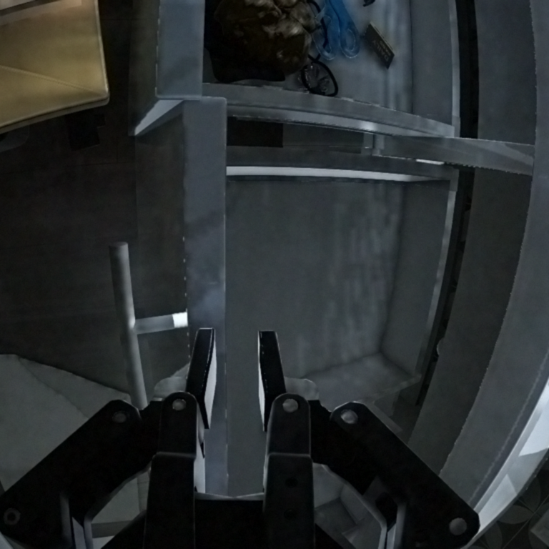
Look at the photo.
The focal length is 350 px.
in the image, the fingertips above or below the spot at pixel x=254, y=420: above
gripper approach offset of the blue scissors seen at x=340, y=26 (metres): 0.290
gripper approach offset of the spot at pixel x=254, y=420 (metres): 0.185
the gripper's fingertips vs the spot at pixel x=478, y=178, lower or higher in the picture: lower
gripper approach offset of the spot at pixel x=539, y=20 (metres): 0.144
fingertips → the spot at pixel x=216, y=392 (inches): 1.6
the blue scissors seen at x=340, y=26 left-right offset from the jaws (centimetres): right: 10.7
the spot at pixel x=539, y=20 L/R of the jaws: right
